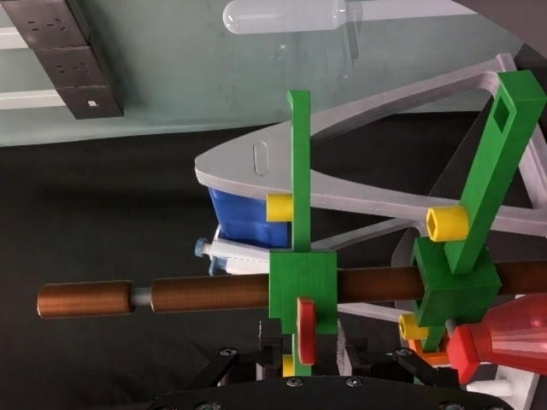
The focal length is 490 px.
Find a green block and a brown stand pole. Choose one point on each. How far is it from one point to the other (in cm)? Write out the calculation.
Green block: at (463, 298), depth ≈ 21.4 cm
Brown stand pole: at (79, 295), depth ≈ 22.1 cm
Difference in the image plane ≈ 17.2 cm
Depth difference = 22.1 − 21.4 = 0.7 cm
Straight-line distance = √(difference in the image plane² + depth difference²) = √(17.2² + 0.7²) = 17.2 cm
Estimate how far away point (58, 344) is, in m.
0.853
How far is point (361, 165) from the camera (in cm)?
94.9
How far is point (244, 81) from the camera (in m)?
0.867
